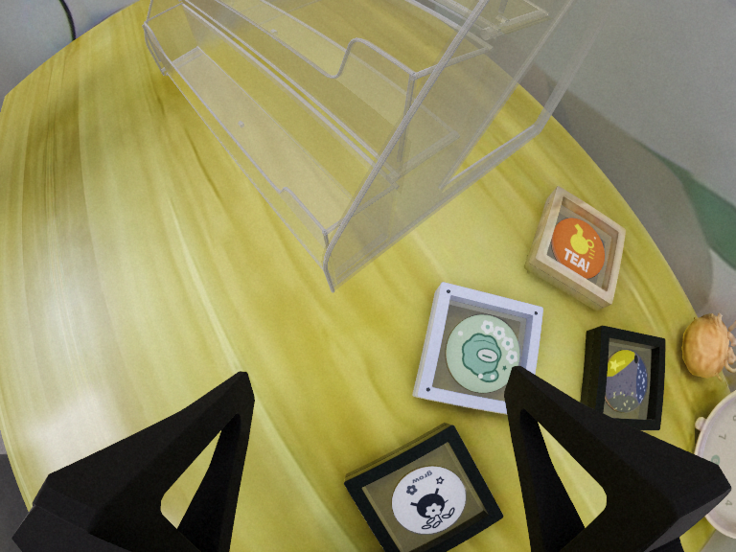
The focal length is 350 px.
the black box at pixel (428, 489) camera range: 0.170m
the white box at pixel (452, 354) to the clear slot rack at pixel (343, 116) dist: 0.141m
pixel (574, 453) depth from viewpoint: 0.066m
the white box at pixel (452, 354) camera range: 0.195m
estimated depth of the small wooden picture box at pixel (563, 233): 0.222m
camera-nearest of the clear slot rack at pixel (343, 116) and pixel (661, 341): the clear slot rack at pixel (343, 116)
the small orange figurine at pixel (698, 356) observed depth: 0.181m
distant one of pixel (644, 342), pixel (533, 517): pixel (644, 342)
